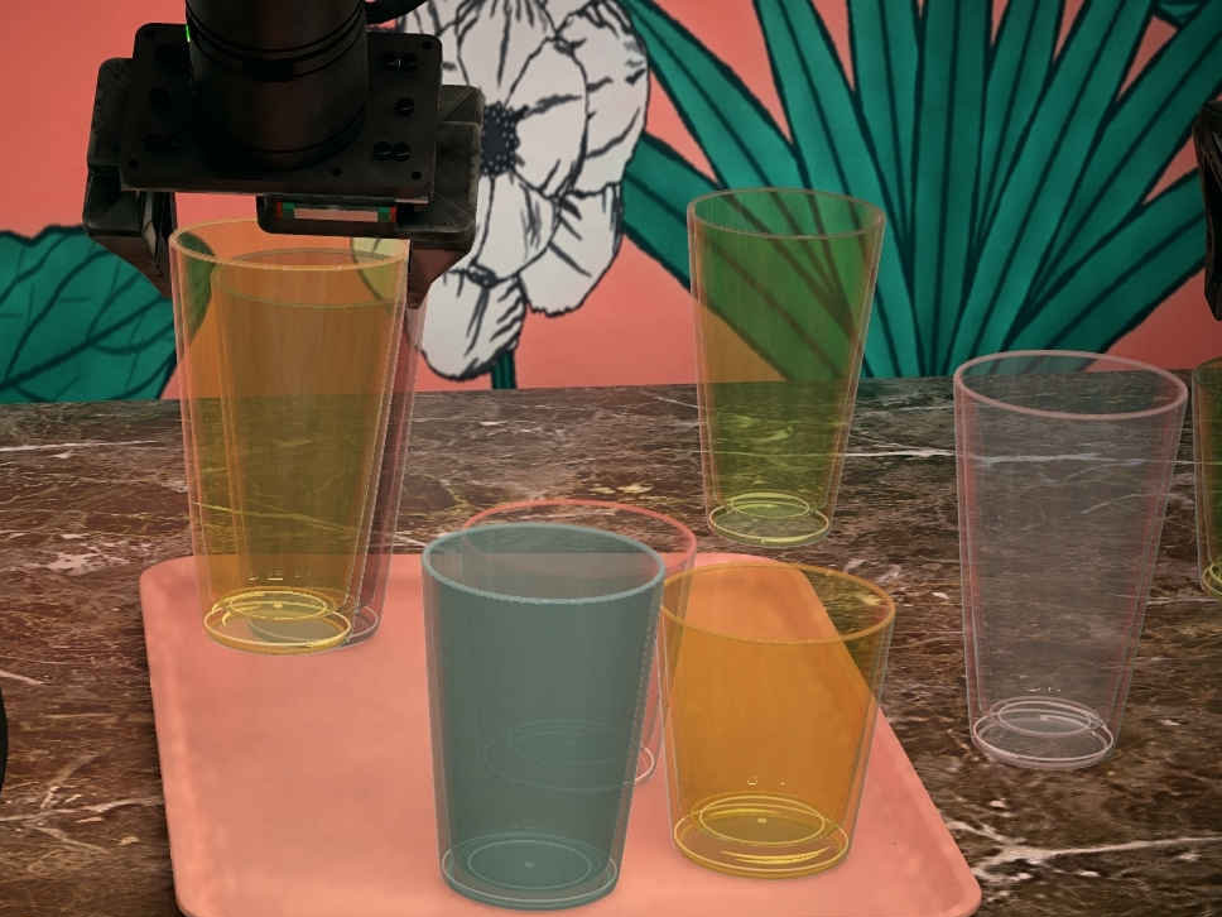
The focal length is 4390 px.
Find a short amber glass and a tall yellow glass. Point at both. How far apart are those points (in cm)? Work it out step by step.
Short amber glass: pixel (790, 706), depth: about 146.0 cm
Tall yellow glass: pixel (297, 306), depth: about 146.8 cm
Offset in the image plane: about 21.2 cm
Depth offset = 146.8 - 146.0 = 0.8 cm
Distance = sqrt(offset in the image plane^2 + depth offset^2) = sqrt(21.2^2 + 0.8^2) = 21.2 cm
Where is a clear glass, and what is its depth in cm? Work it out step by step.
Pixel: (1107, 435)
Opposite edges: (1070, 351), (1070, 769)
Size in the image = 769 - 351 = 418 px
Actual size: about 15.5 cm
Depth = focal length * actual size / size in the image = 4390 * 15.5 / 418 = 162.8 cm
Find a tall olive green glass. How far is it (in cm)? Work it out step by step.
Pixel: (787, 288)
Opposite edges: (786, 186), (786, 547)
Size in the image = 547 - 186 = 361 px
Actual size: about 15.4 cm
Depth = focal length * actual size / size in the image = 4390 * 15.4 / 361 = 187.3 cm
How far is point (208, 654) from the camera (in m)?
1.69
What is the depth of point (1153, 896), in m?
1.50
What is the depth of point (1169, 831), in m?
1.55
